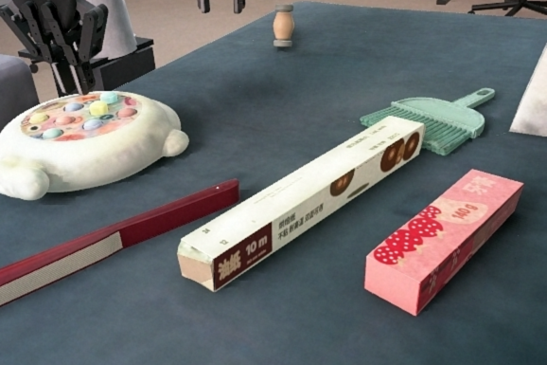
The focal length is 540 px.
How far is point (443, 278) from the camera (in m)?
0.42
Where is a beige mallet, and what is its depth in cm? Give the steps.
Pixel: (279, 28)
Opposite edges: (283, 4), (283, 47)
Apparent span = 47 - 4 = 43 px
True span: about 7.3 cm
Depth = focal length * true span / apparent span = 540 * 7.3 / 43 = 91.7 cm
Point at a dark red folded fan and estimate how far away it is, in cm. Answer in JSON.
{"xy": [73, 257], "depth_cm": 46.3}
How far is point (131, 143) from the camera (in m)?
0.59
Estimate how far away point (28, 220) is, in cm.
54.8
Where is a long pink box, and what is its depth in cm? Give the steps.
Pixel: (433, 246)
Opposite edges: (420, 213), (469, 259)
Apparent span = sqrt((469 - 420)^2 + (259 - 213)^2) = 67 px
True span: about 5.4 cm
Depth = focal length * true span / apparent span = 540 * 5.4 / 67 = 43.5 cm
